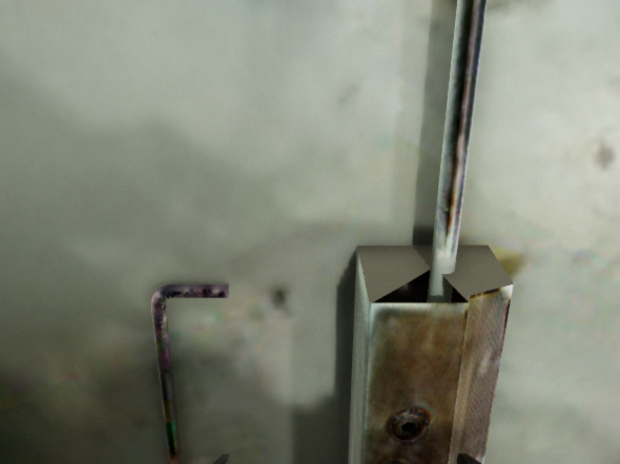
Measured from the camera, the closer of point 195,360 and the rusty perforated metal bar at pixel 397,378 is the rusty perforated metal bar at pixel 397,378.
The black hex key at pixel 214,291 lies at roughly 20.9 cm from the camera.
Point 111,343 sits 22.4 cm from the camera.
The actual distance between the rusty perforated metal bar at pixel 397,378 and the black hex key at pixel 214,291 is close to 7.0 cm.
Point 11,193 lies at roughly 19.9 cm from the camera.
